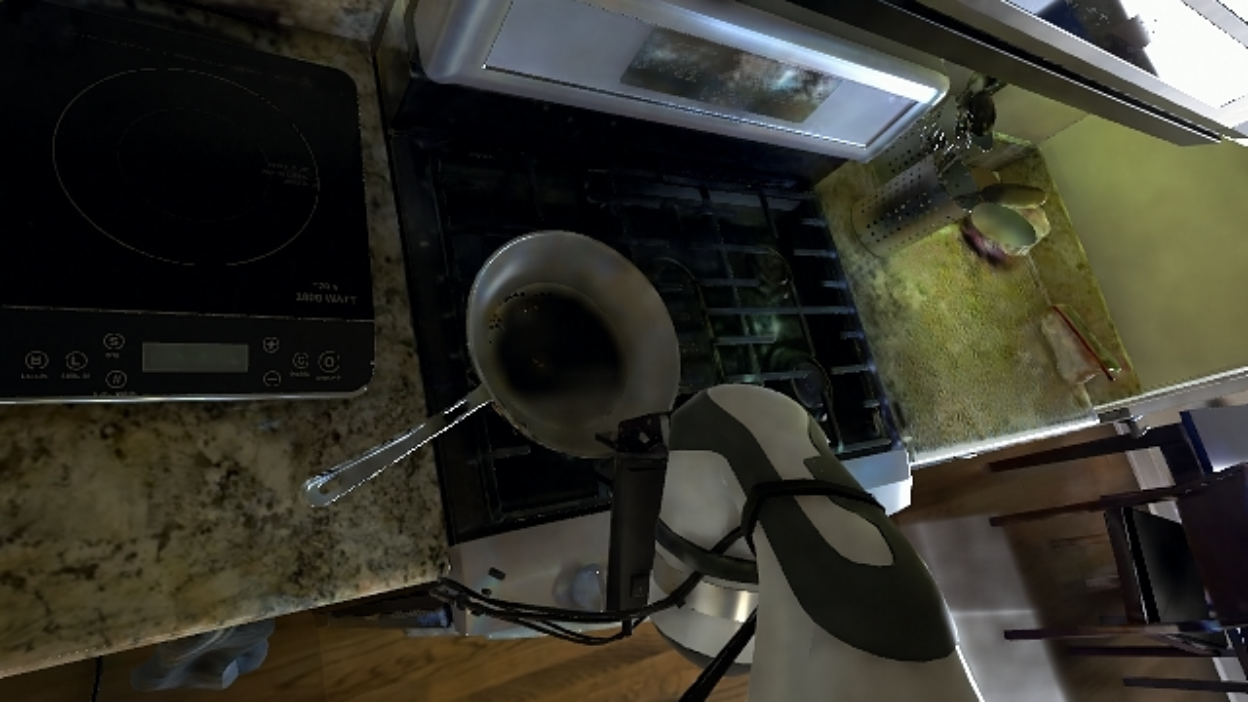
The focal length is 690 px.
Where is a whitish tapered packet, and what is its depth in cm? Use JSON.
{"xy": [1075, 357], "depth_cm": 146.4}
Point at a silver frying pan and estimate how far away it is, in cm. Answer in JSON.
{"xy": [535, 326], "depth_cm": 79.6}
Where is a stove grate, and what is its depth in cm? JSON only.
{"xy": [810, 219], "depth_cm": 117.1}
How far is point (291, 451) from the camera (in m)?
0.639
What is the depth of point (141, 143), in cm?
60.0
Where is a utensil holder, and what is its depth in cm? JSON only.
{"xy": [919, 227], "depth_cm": 119.5}
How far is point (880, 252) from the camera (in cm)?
126.9
